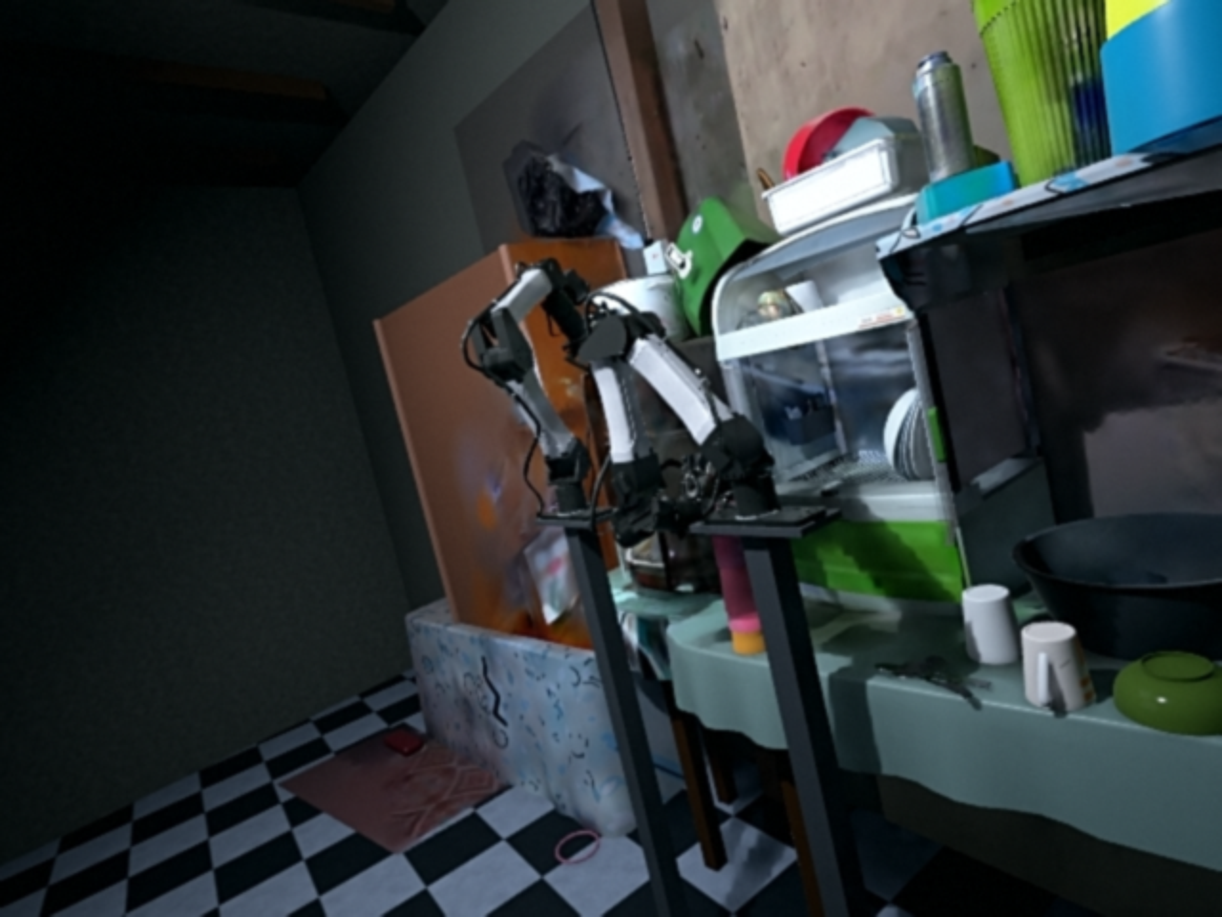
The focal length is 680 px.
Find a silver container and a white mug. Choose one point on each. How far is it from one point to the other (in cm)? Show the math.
Silver container: pixel (951, 138), depth ~ 101.5 cm
White mug: pixel (1001, 627), depth ~ 103.4 cm
Offset in the image plane ~ 73.5 cm
Depth offset = 103.4 - 101.5 = 1.9 cm
Total distance = sqrt(offset in the image plane**2 + depth offset**2) = sqrt(73.5**2 + 1.9**2) = 73.5 cm
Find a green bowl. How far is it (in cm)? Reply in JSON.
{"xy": [1154, 686], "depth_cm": 82.3}
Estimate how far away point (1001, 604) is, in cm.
103.4
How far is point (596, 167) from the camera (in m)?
2.256
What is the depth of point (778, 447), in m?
1.608
